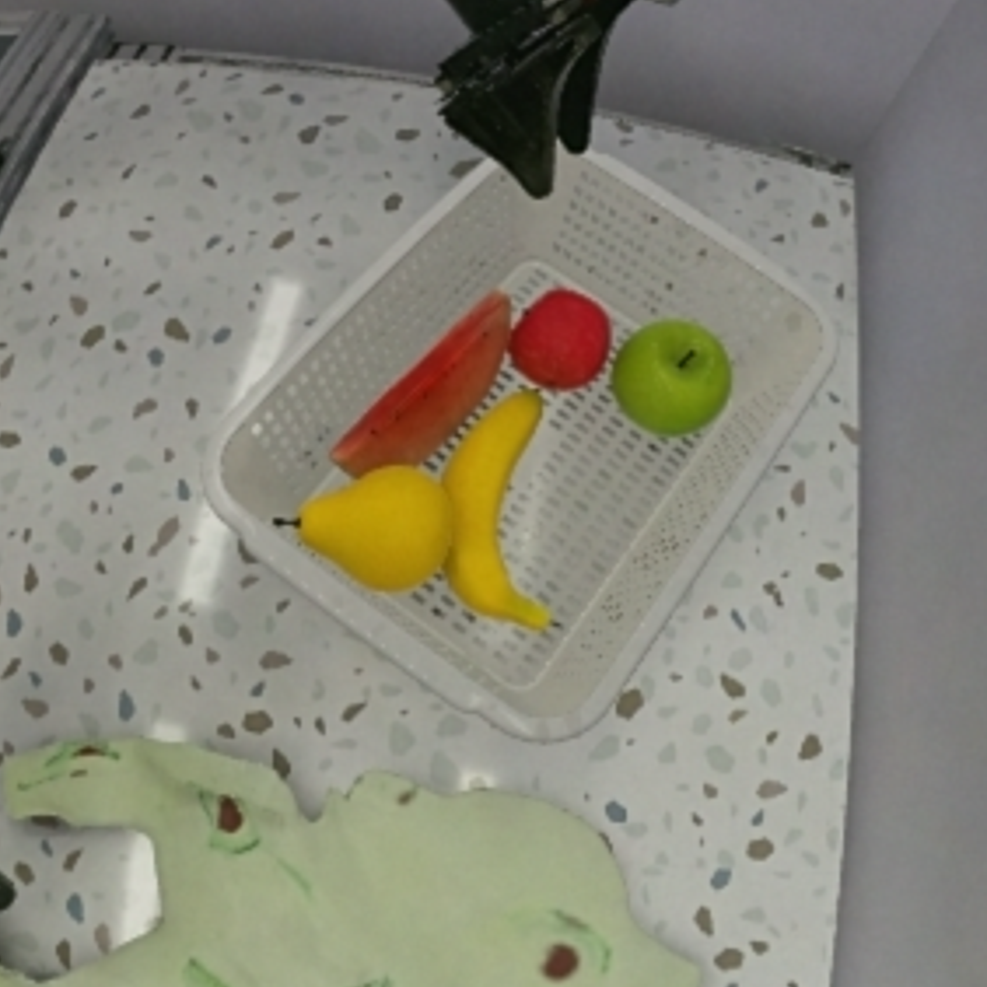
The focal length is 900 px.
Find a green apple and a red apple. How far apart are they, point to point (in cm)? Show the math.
Green apple: pixel (684, 376), depth: about 56.1 cm
Red apple: pixel (547, 344), depth: about 55.8 cm
Offset across the image: about 8.9 cm
Depth offset = 56.1 - 55.8 = 0.3 cm
Straight-line distance = sqrt(offset across the image^2 + depth offset^2) = sqrt(8.9^2 + 0.3^2) = 8.9 cm
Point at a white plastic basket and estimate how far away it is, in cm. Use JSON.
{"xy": [474, 684], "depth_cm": 44.6}
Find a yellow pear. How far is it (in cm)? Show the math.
Position in the image: (404, 547)
Edges: (350, 486), (398, 590)
Size in the image = sqrt((398 - 350)^2 + (590 - 486)^2) = 115 px
Real size: about 6.5 cm
Distance = focal length * real size / size in the image = 900 * 6.5 / 115 = 50.9 cm
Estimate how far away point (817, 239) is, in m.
0.720
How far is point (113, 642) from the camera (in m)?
0.508
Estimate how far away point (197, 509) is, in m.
0.545
